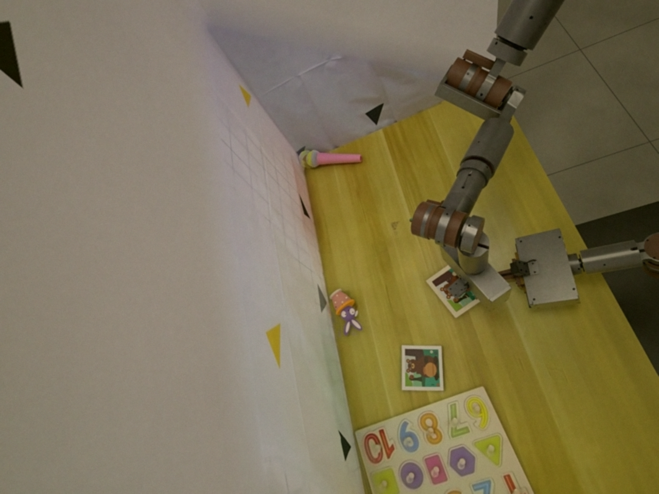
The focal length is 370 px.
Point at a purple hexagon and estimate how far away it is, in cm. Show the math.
Pixel: (458, 462)
Edge pixels: (447, 461), (476, 461)
Apparent span = 476 - 447 = 29 px
Physical span: about 5.3 cm
Depth = focal length * physical span / apparent span = 370 * 5.3 / 29 = 67.6 cm
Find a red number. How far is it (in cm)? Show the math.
Pixel: (382, 449)
Edge pixels: (364, 452), (393, 441)
Apparent span = sqrt((393 - 364)^2 + (452 - 441)^2) = 31 px
Physical span: about 6.8 cm
Depth = focal length * physical span / apparent span = 370 * 6.8 / 31 = 81.2 cm
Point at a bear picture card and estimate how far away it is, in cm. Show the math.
Pixel: (417, 372)
Edge pixels: (422, 345), (422, 390)
Apparent span = 390 - 345 = 45 px
Physical span: about 9.3 cm
Depth = focal length * physical span / apparent span = 370 * 9.3 / 45 = 76.5 cm
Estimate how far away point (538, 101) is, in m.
1.75
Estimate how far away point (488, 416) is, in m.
0.72
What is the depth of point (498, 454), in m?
0.69
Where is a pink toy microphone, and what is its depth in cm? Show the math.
Pixel: (311, 160)
Edge pixels: (306, 158), (361, 158)
Apparent span = 361 - 306 = 55 px
Physical span: about 16.5 cm
Depth = focal length * physical span / apparent span = 370 * 16.5 / 55 = 111.0 cm
